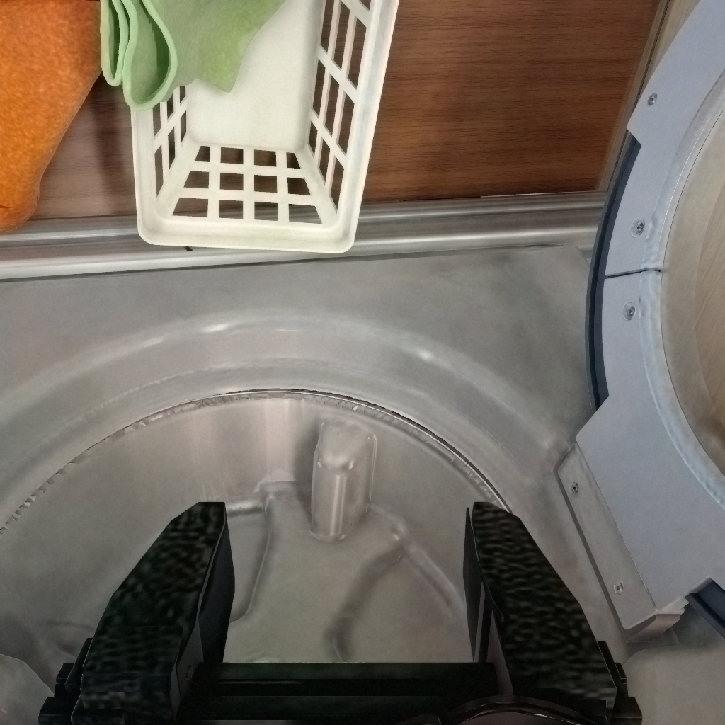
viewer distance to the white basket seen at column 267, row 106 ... 336mm
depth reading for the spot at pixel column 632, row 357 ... 246mm
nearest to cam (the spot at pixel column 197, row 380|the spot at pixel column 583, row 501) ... the spot at pixel column 583, row 501
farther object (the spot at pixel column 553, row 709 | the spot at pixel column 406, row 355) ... the spot at pixel column 406, row 355
